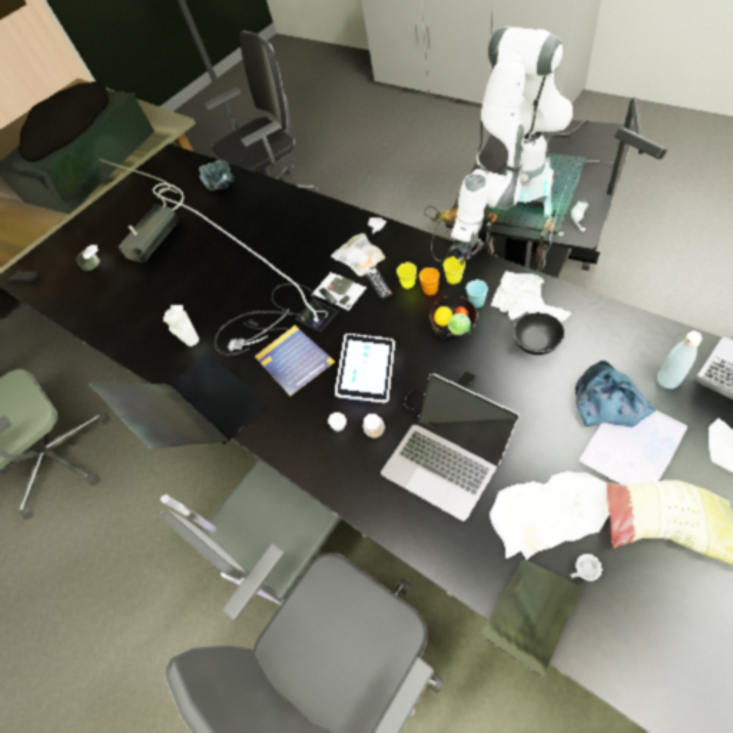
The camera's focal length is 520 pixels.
**Question:** Distance of the white cloth at [514, 301] from the lens? I need it in feet. Return JSON.
**Answer:** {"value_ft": 6.4}

**Question:** The small white cup at [591, 566] vs the open laptop at [438, 464]: is the first one nearer the camera? Return JSON.
**Answer:** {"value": true}

**Question:** At what distance from the camera does the long grey box at [145, 242] appear? I need it in feet. Return JSON.
**Answer:** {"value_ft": 8.1}

**Question:** Work out how far the dark screen at [199, 403] is from the camera's viewpoint. I need it in feet. Return JSON.
**Answer:** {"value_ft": 6.5}

**Question:** distance from camera to the dark rectangular slab at [539, 633]? I need it in feet. Return JSON.
**Answer:** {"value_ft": 4.5}

**Question:** Is the spot at pixel [484, 337] at less than 10 ft from the camera? Return JSON.
**Answer:** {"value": true}

